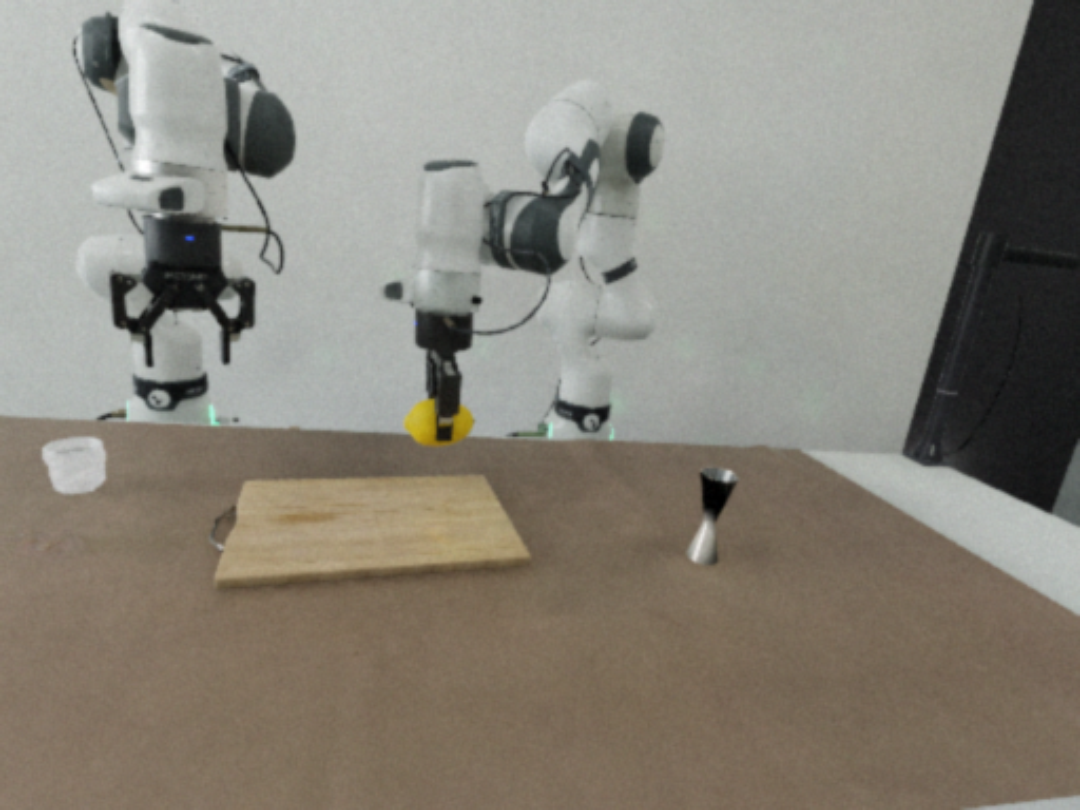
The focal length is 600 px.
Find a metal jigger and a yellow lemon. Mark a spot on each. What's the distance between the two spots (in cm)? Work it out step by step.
Metal jigger: at (711, 488), depth ≈ 73.5 cm
Yellow lemon: at (422, 425), depth ≈ 80.1 cm
Difference in the image plane ≈ 37.2 cm
Depth difference = 80.1 - 73.5 = 6.6 cm
Straight-line distance = √(difference in the image plane² + depth difference²) = √(37.2² + 6.6²) = 37.8 cm
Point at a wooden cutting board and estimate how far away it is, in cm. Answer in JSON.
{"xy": [296, 522], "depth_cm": 71.9}
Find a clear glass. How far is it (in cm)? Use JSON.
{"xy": [85, 469], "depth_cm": 74.8}
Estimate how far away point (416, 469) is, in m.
0.949
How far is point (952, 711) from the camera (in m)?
0.550
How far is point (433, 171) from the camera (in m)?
0.712
